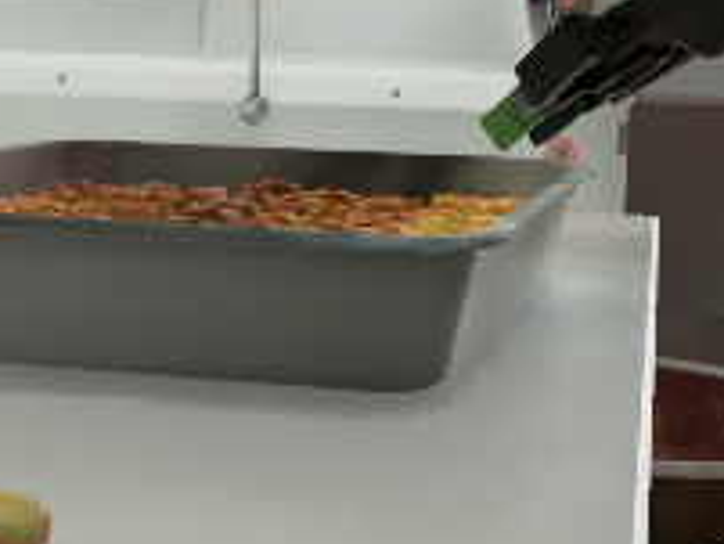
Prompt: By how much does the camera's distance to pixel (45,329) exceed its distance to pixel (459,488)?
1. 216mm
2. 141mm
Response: 2. 141mm

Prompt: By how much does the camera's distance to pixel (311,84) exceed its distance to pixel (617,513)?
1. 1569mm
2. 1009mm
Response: 2. 1009mm

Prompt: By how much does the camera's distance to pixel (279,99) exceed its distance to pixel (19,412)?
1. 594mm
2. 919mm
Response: 2. 919mm

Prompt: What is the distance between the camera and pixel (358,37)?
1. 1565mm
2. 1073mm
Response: 1. 1565mm

